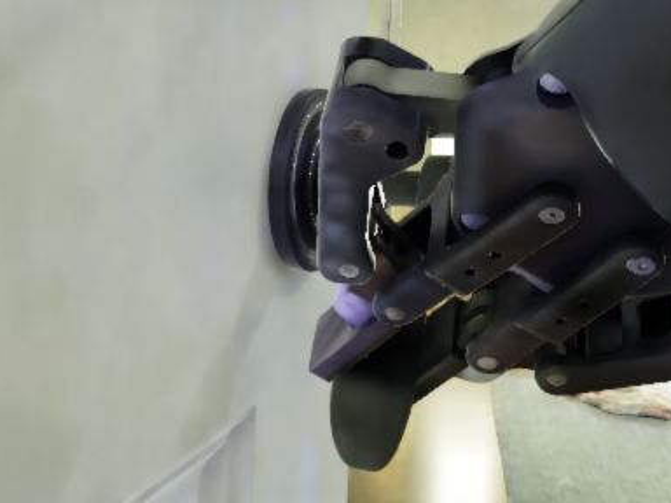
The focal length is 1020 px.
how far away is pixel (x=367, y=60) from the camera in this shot approximately 22.7 centimeters
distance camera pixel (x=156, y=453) approximately 27.7 centimeters
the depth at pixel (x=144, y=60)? approximately 25.1 centimeters
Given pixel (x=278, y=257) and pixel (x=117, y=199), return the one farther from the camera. pixel (x=278, y=257)
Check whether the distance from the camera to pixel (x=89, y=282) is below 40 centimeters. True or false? true
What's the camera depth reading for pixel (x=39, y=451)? approximately 22.5 centimeters
